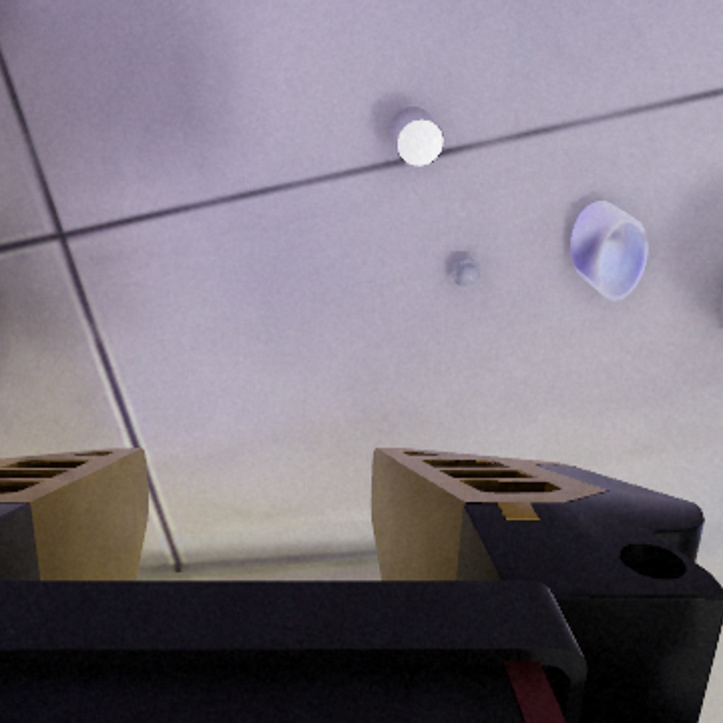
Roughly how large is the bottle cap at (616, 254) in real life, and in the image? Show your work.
Actual size ≈ 3.1 cm
Opposite edges: (576, 220), (640, 275)
Size in the image = √((640 - 576)² + (275 - 220)²) = 84 px
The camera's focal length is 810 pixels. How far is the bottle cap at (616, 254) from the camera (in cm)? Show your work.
Depth = focal length · actual size / size in the image = 810 · 3.1 / 84 = 29.9 cm
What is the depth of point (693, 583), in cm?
7.4
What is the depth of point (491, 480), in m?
0.104
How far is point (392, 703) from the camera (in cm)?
5.6
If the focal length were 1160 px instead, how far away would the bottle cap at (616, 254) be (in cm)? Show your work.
Depth = focal length · actual size / size in the image = 1160 · 3.1 / 84 = 42.8 cm
